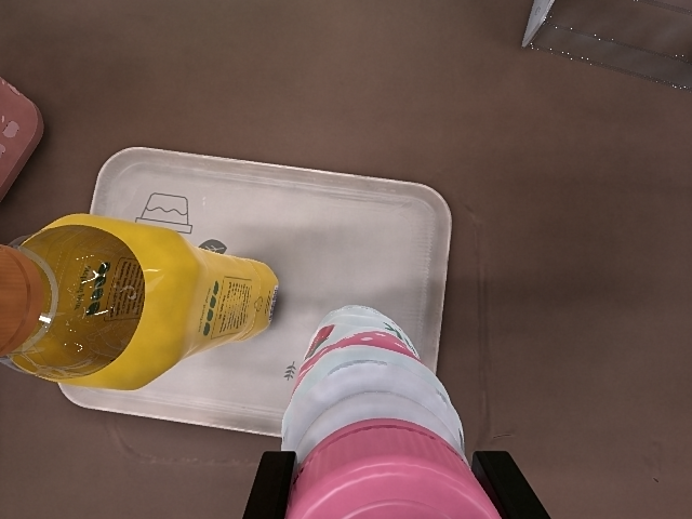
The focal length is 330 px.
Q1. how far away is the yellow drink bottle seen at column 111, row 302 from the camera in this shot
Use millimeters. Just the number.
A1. 100

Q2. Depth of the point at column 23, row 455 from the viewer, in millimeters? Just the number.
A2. 274

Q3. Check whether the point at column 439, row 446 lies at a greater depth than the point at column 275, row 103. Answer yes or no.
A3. no

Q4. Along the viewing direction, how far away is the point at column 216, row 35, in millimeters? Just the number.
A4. 312

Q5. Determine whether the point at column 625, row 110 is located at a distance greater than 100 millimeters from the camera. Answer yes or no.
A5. yes

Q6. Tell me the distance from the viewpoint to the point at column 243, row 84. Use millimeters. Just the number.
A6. 306

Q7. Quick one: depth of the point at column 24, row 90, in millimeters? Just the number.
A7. 308

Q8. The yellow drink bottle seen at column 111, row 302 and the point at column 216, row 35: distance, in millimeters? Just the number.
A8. 313

